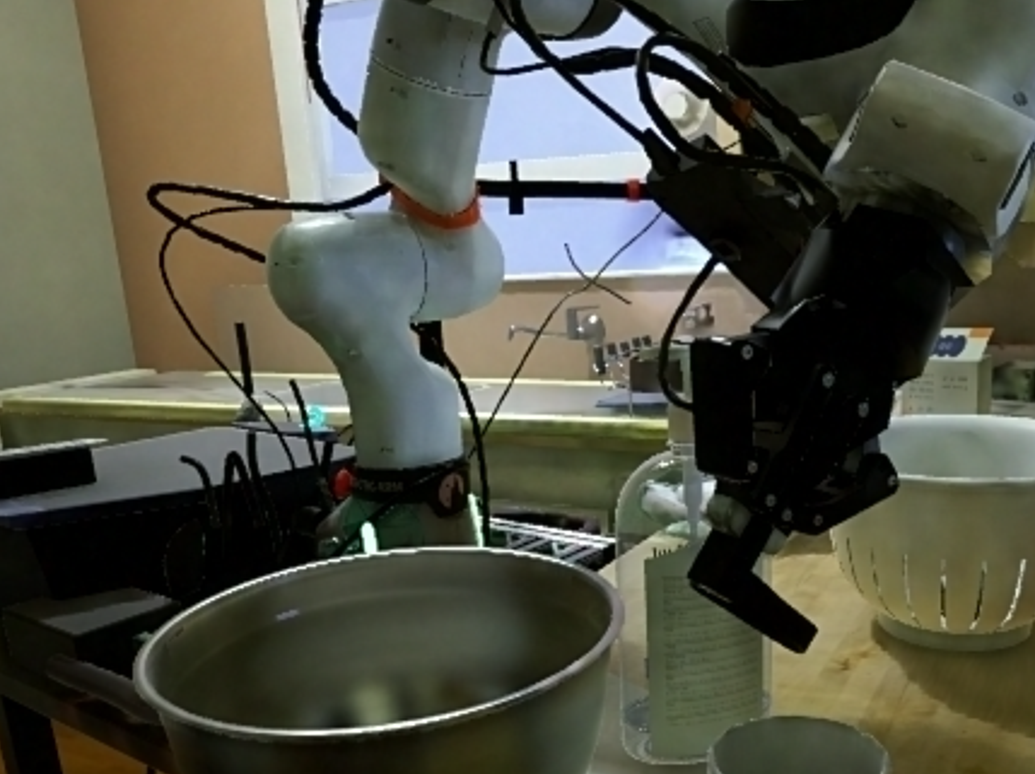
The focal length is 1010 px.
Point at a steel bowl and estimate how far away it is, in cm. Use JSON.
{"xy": [353, 731], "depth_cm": 42.9}
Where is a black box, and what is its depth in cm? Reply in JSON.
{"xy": [18, 464], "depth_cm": 105.4}
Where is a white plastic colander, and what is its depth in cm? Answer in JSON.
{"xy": [1007, 505], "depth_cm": 72.5}
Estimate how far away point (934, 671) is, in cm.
77.7
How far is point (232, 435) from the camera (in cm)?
137.6
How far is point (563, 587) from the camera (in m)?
0.63
